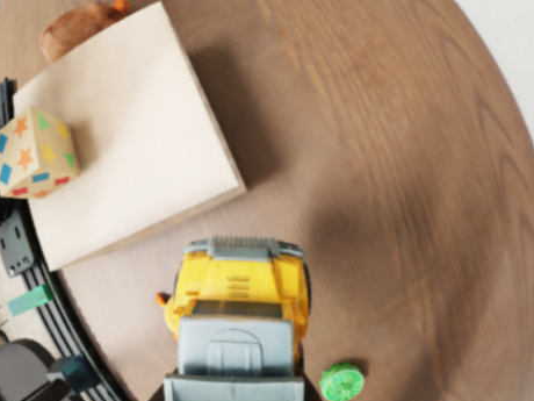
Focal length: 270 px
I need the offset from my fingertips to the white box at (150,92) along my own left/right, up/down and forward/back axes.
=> Left 7.4 cm, up 10.9 cm, forward 14.0 cm.
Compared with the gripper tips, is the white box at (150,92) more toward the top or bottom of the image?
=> Top.
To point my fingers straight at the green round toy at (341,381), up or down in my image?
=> Down.
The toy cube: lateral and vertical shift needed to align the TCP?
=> Left 14.4 cm, up 8.2 cm.
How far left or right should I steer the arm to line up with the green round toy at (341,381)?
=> Right 10.4 cm.
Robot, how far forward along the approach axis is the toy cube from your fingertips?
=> Approximately 7.3 cm.
